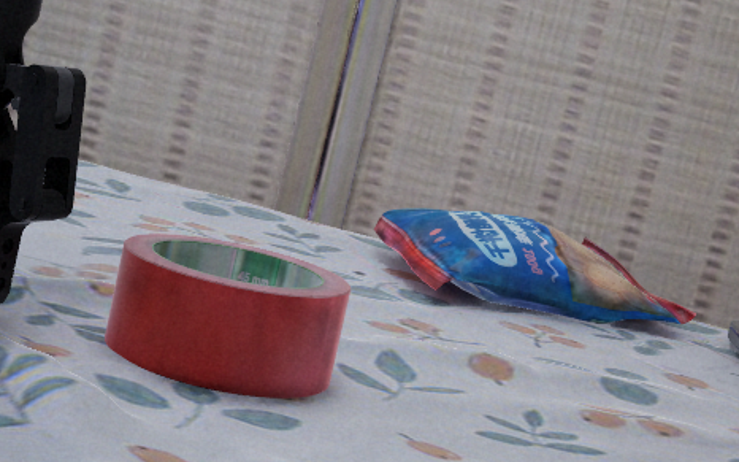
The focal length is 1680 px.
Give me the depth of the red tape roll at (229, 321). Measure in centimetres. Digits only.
68.3

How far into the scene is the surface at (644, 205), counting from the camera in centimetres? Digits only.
126.7

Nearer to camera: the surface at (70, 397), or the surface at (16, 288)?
surface at (70, 397)

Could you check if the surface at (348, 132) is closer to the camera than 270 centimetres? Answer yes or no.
yes

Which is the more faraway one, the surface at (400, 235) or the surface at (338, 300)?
surface at (400, 235)

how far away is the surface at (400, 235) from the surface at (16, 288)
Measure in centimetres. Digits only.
33.8

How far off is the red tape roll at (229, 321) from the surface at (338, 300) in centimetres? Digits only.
5.3

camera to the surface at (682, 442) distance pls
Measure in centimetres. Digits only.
78.1

